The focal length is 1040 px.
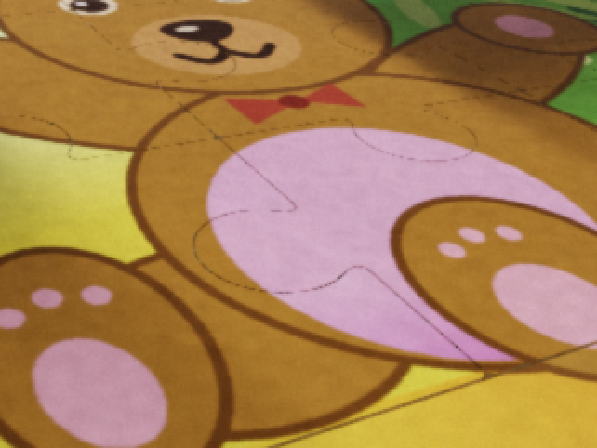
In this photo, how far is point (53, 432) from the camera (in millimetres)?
65

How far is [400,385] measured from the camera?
7.3 cm

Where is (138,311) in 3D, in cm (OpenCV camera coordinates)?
(-1.2, 0.6, 7.7)

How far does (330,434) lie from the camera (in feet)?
0.224

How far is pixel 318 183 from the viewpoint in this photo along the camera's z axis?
0.099 m

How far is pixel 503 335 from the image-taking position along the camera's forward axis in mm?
80

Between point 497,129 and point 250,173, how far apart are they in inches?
1.23

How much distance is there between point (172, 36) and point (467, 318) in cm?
6.4

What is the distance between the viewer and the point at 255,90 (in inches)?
4.61

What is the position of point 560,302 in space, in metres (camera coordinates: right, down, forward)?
(0.021, 0.006, 0.085)

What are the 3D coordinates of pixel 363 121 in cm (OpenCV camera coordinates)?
(0.7, -1.1, 11.2)

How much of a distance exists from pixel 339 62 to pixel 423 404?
64 mm

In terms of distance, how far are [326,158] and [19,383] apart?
44 mm

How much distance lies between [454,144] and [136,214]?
37 mm

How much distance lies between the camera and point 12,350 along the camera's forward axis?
7.2 centimetres

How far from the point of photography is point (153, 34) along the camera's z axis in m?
0.130

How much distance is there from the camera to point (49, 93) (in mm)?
110
